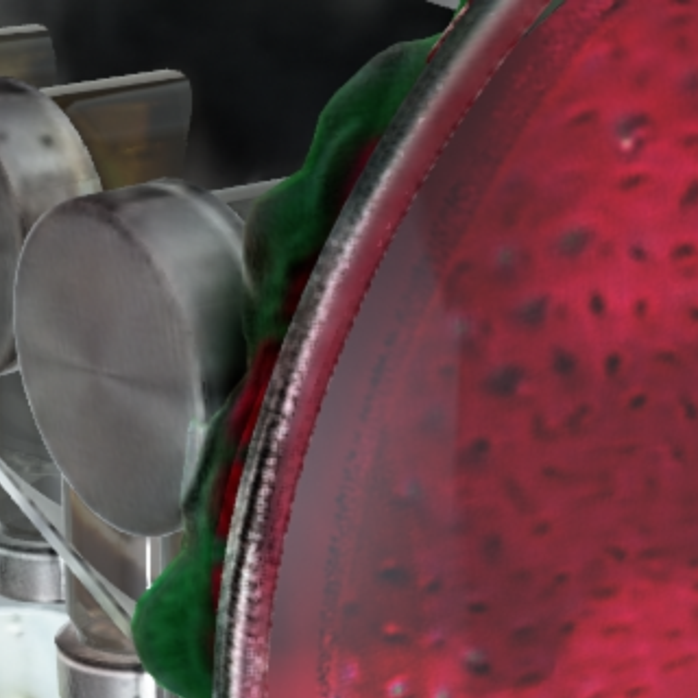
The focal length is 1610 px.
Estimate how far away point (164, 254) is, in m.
0.197
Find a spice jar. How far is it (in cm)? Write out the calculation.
Position in the image: (116, 302)
Opposite edges: (93, 513), (158, 179)
Span in pixels = √((158 − 93)² + (513 − 179)²) = 340 px
True span ≈ 4.7 cm
Depth = focal length × true span / span in pixels = 1610 × 4.7 / 340 = 22.3 cm
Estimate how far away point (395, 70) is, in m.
0.193
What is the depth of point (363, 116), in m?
0.192
